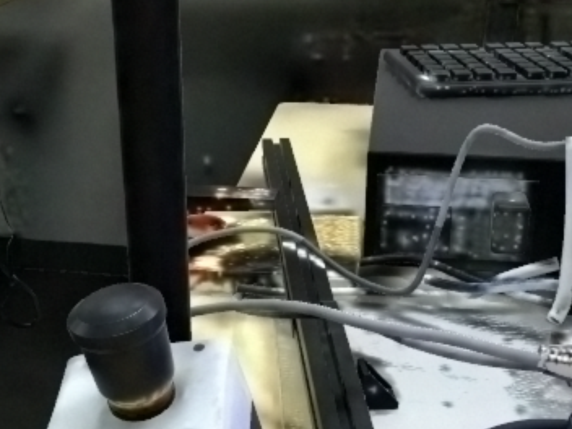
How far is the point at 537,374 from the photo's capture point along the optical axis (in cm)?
57.7

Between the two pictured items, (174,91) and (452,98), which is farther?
(452,98)

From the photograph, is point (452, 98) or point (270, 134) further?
point (270, 134)

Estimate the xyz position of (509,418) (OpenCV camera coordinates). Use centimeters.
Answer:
(12.1, 11.1, 53.2)

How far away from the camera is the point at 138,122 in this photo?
41.7 cm

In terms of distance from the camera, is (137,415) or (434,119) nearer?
(137,415)

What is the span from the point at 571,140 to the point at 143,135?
0.299 metres

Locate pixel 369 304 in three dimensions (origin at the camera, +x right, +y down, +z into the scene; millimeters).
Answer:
(56, 60, 658)

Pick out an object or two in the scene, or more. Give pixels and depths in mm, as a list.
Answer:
- keyboard (517, 70): 885 mm
- emergency stop button box (117, 428): 374 mm

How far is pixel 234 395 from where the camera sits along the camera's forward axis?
39.9 centimetres

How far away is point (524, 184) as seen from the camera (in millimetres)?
708

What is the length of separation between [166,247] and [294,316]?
0.119 metres

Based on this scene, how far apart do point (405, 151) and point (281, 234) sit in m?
0.112

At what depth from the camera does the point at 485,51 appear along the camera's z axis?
3.071 feet

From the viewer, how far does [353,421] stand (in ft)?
1.577

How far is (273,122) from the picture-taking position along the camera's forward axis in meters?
1.098

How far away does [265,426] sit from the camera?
0.538 metres

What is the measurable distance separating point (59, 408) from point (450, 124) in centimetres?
47.0
